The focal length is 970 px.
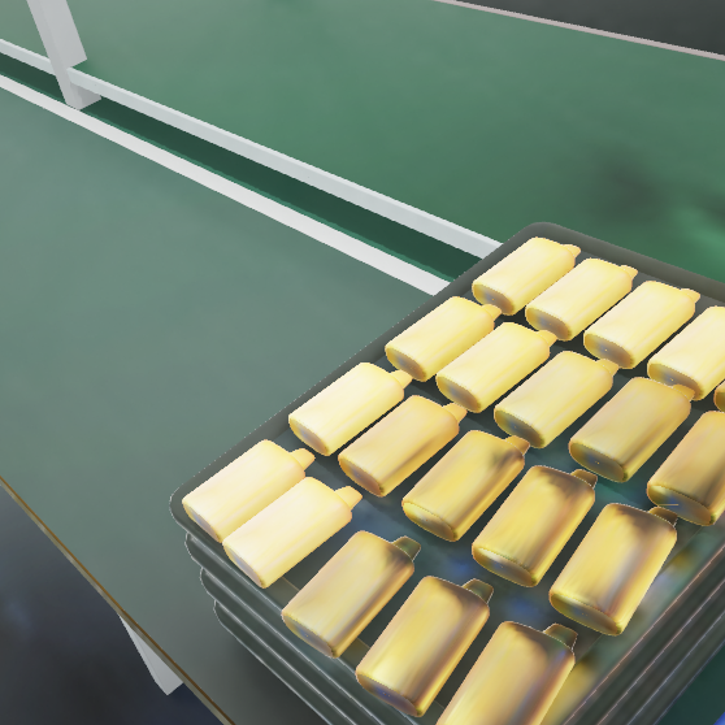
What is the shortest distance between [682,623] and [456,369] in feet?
0.694

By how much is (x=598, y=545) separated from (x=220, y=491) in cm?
23.3

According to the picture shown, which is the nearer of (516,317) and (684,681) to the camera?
(684,681)

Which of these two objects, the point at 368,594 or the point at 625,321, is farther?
the point at 625,321

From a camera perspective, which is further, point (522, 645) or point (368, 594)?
point (368, 594)

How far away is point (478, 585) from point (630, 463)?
120 mm

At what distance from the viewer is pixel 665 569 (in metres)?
0.537

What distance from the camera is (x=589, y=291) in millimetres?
696

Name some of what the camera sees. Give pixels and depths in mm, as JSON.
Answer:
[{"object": "yellow container", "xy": [289, 517], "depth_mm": 582}]

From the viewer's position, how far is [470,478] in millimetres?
578

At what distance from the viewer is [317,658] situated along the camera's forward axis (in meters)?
0.571

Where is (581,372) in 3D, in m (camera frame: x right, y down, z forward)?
(0.142, 0.007, 0.634)

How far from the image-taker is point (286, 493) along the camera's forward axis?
60.2cm

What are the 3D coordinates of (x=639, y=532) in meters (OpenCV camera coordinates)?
(0.151, 0.092, 0.529)

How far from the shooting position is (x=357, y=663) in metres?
0.520

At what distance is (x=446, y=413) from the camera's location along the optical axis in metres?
0.625

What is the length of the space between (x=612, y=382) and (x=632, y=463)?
98mm

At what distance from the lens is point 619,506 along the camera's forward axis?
1.791 ft
